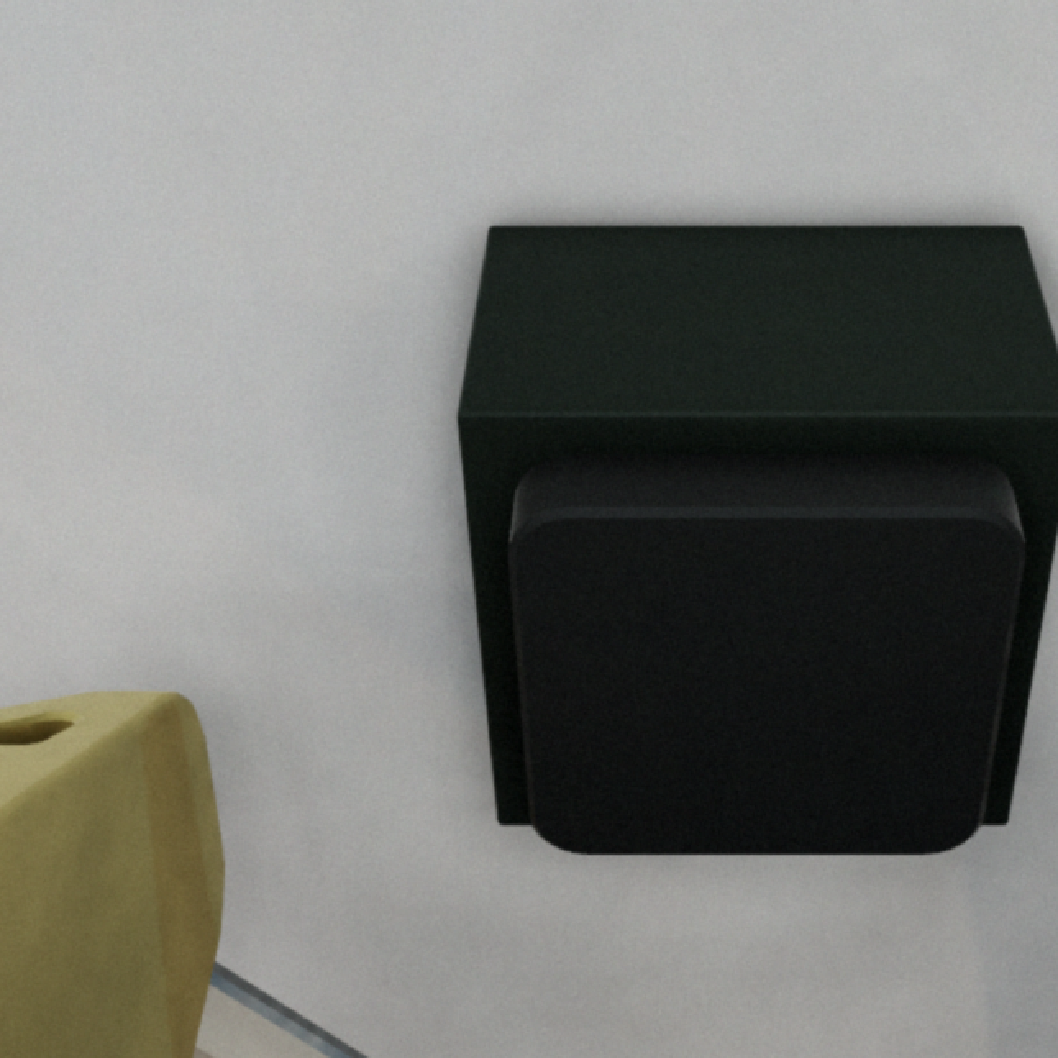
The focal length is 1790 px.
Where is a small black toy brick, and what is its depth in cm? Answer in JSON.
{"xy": [817, 433], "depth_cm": 9.2}
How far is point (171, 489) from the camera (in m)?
0.119
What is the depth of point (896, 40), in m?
0.099
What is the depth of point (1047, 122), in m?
0.102
